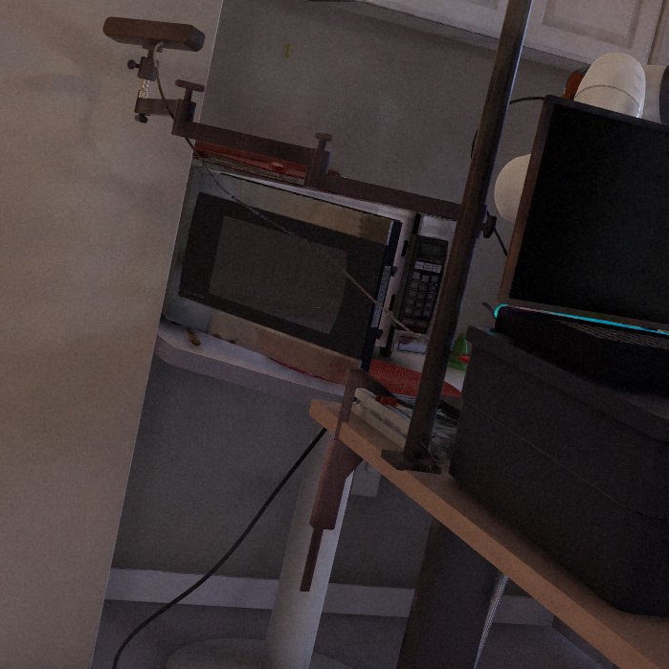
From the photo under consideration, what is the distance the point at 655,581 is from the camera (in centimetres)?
131.3

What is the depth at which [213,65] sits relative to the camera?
9.602ft

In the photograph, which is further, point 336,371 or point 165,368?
point 165,368

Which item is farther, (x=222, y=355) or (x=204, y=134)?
(x=222, y=355)

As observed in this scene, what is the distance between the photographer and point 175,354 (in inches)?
90.98

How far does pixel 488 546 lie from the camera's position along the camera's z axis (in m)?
1.50

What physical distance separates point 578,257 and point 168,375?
5.035 ft

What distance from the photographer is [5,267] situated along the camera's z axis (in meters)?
2.27

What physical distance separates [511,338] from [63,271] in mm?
920

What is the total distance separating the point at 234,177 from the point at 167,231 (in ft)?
0.51

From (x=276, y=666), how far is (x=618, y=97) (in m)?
1.35

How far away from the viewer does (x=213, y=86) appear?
293.6 centimetres

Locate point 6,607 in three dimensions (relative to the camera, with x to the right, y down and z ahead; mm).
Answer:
(-581, 483, 2399)

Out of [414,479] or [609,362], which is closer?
[609,362]

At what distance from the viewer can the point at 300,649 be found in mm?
2733

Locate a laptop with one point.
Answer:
(641, 220)

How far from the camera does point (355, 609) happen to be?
333.4 cm

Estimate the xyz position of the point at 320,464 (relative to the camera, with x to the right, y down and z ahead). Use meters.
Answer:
(-0.029, 0.259, 2.683)
